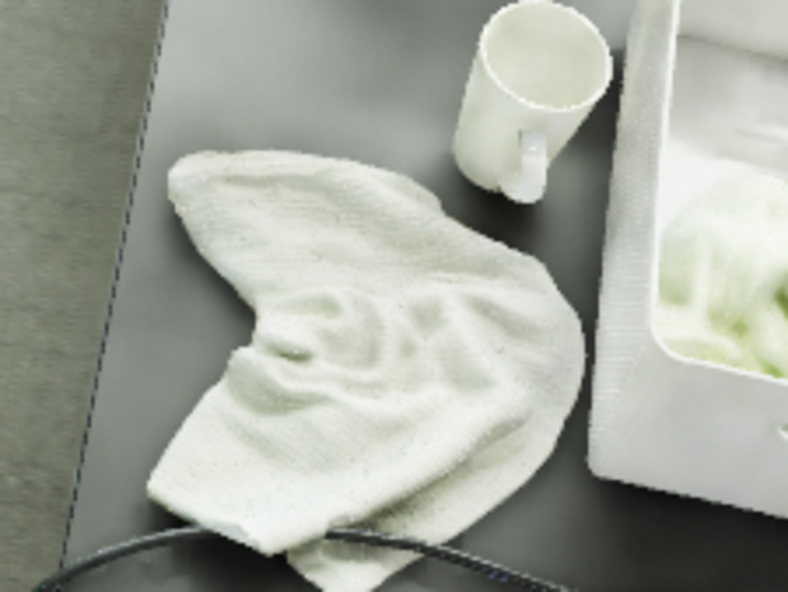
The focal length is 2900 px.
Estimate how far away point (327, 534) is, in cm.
167.3
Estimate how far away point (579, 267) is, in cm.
182.2
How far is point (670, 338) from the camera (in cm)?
175.5
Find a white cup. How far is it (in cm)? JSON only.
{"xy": [502, 145], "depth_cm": 178.5}
